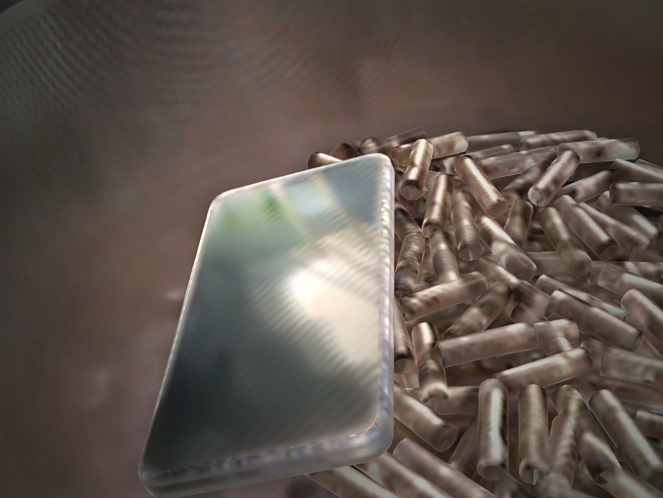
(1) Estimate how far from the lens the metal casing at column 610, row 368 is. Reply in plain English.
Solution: In camera coordinates, the metal casing at column 610, row 368 has a depth of 30 centimeters.
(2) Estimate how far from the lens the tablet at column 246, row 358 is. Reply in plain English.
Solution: In camera coordinates, the tablet at column 246, row 358 has a depth of 29 centimeters.
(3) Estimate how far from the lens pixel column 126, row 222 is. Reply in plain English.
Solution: In camera coordinates, pixel column 126, row 222 has a depth of 37 centimeters.
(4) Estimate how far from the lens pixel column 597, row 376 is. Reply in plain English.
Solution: In camera coordinates, pixel column 597, row 376 has a depth of 31 centimeters.
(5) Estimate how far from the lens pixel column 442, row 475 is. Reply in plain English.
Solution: In camera coordinates, pixel column 442, row 475 has a depth of 27 centimeters.
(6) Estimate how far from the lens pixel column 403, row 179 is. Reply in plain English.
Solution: In camera coordinates, pixel column 403, row 179 has a depth of 38 centimeters.
